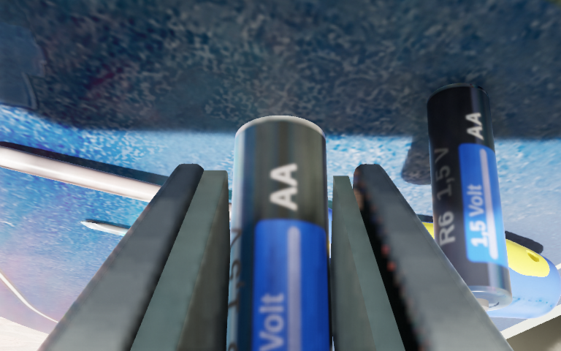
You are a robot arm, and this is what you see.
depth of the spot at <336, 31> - 117 mm
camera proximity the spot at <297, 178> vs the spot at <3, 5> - The spot at <297, 178>
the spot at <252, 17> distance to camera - 115 mm
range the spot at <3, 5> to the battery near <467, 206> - 102 mm
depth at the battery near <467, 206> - 114 mm
